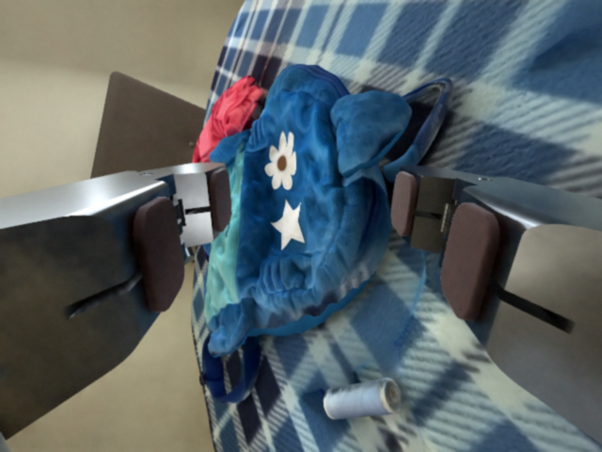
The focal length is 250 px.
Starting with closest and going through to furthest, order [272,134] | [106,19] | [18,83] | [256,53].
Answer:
[272,134]
[256,53]
[18,83]
[106,19]

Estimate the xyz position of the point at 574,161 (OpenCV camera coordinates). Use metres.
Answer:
(0.142, -0.033, 0.131)

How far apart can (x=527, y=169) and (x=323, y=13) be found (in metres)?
0.310

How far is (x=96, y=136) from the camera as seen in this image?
69.0 centimetres

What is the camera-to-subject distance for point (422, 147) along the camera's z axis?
0.604 ft

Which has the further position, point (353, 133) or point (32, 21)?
point (32, 21)

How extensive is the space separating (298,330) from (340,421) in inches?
3.17

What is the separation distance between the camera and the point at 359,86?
0.253 m

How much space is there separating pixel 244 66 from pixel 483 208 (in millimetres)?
552

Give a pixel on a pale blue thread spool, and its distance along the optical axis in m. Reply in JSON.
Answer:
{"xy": [340, 401], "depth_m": 0.195}

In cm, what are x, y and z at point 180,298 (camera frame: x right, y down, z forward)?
(-35.4, 21.1, 73.8)

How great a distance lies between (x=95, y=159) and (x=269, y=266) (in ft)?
1.964

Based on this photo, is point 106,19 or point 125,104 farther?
point 106,19

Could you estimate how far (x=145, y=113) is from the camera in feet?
2.214

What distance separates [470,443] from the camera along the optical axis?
0.147 m

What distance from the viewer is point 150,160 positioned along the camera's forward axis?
659 millimetres

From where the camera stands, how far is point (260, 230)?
0.867 feet

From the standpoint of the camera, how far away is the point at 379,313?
0.202 m
